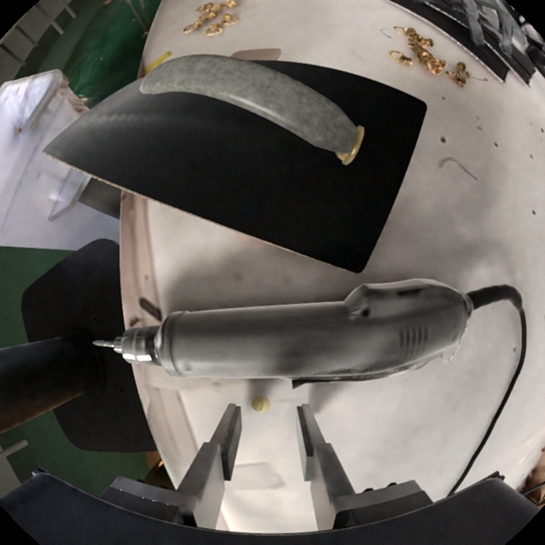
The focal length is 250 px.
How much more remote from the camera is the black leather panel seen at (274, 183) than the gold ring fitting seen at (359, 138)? 2.9cm.
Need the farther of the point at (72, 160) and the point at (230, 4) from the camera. The point at (230, 4).
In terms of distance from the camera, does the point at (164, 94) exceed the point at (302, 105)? Yep.
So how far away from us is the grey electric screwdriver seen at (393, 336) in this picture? 10.0cm.
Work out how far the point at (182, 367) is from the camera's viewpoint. 10.6cm.
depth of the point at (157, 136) 11.7cm.
